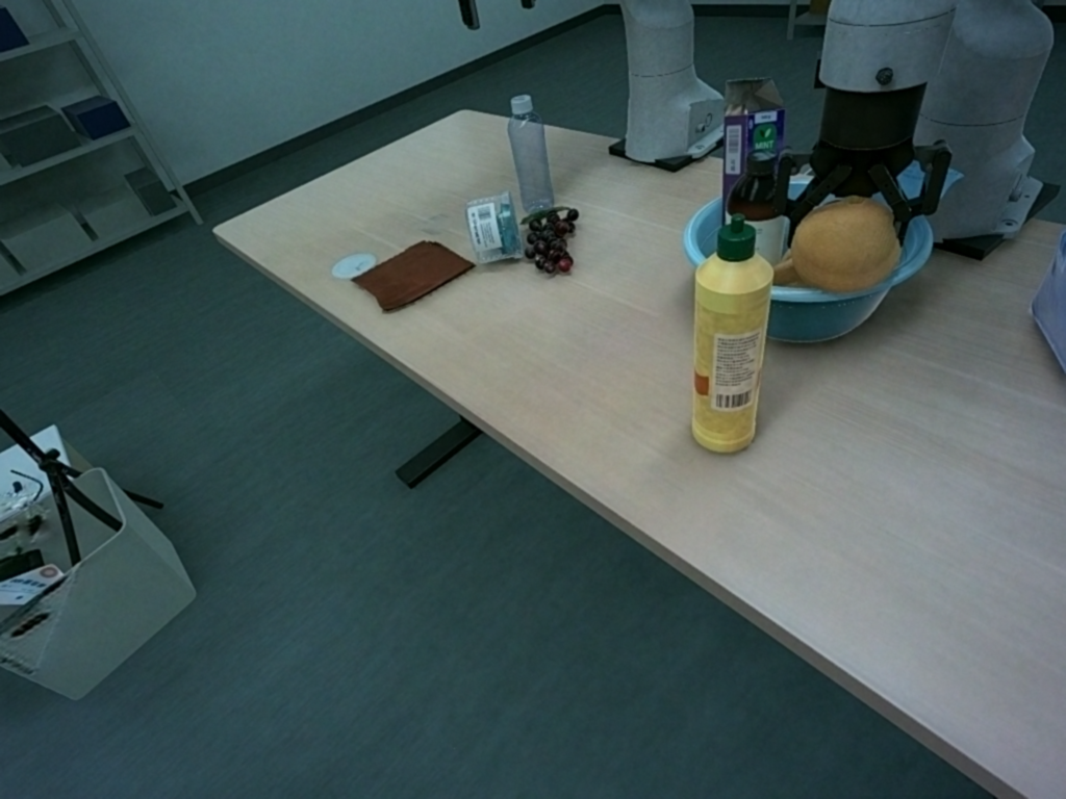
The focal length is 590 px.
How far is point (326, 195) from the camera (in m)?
1.27
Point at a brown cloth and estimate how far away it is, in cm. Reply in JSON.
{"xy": [406, 284], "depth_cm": 91.9}
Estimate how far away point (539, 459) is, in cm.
62.4
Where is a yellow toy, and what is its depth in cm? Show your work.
Location: (857, 246)
Opposite edges: (793, 238), (901, 250)
Span in the image = √((901 − 793)² + (250 − 238)²) = 109 px
Physical span ≈ 10.0 cm
Distance from the camera = focal length × physical span / span in the image = 590 × 10.0 / 109 = 54.1 cm
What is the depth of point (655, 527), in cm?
54.0
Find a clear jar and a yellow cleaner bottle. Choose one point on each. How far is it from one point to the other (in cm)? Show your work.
Clear jar: at (482, 230), depth ≈ 87.1 cm
Yellow cleaner bottle: at (741, 344), depth ≈ 49.2 cm
Gap in the image plane ≈ 32.1 cm
Depth gap = 87.1 − 49.2 = 37.9 cm
Straight-line distance = √(gap in the image plane² + depth gap²) = √(32.1² + 37.9²) = 49.7 cm
